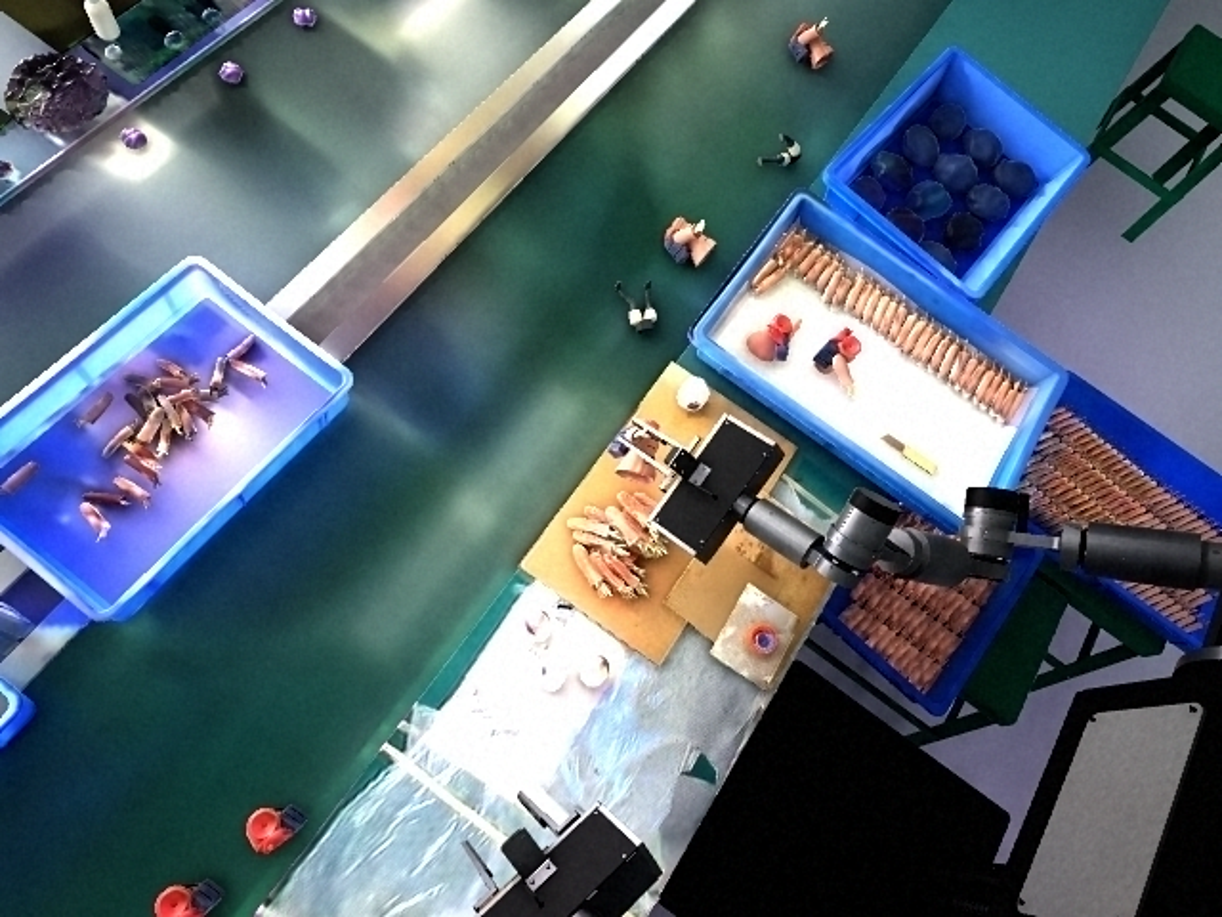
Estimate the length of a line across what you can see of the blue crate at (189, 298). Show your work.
Real span: about 42.7 cm
Edge pixels: (19, 558), (271, 311)
Apparent span = sqrt((271 - 19)^2 + (558 - 311)^2) = 353 px
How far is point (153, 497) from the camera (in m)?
1.124
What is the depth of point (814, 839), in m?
1.542
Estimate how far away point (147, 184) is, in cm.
129.4
